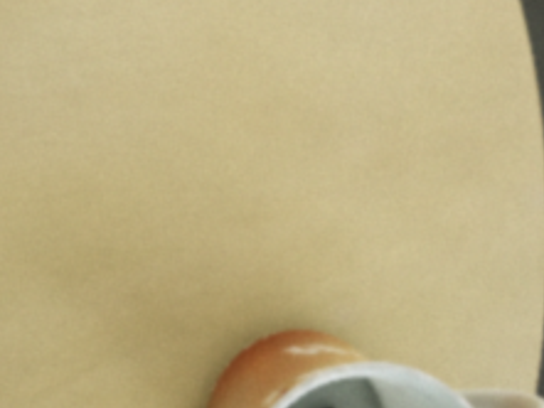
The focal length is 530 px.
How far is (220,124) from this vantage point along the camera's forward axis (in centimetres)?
28.5

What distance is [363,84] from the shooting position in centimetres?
30.6

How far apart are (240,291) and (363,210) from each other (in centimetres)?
8.1

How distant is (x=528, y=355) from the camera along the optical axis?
0.989 feet

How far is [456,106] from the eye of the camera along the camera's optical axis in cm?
31.6

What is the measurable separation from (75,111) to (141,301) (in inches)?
4.11

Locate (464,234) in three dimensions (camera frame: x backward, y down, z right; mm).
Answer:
(-305, 17, 107)

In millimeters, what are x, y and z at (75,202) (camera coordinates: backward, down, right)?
(-264, -1, -101)

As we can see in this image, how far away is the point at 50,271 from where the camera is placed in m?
0.257

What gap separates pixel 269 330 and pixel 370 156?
0.111 m

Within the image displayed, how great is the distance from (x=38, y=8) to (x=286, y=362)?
222 millimetres

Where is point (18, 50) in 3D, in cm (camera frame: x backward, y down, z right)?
(-26.9, -8.1, -13.3)

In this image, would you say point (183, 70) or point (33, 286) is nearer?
point (33, 286)

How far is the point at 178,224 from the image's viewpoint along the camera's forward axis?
0.273 m

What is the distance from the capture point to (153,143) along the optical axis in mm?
277

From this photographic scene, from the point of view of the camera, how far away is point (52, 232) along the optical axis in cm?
26.0

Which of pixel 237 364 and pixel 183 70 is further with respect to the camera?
pixel 183 70

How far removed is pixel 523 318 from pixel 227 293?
16.6cm

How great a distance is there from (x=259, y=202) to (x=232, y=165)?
2.5cm

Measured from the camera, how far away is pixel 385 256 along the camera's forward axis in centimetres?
29.3
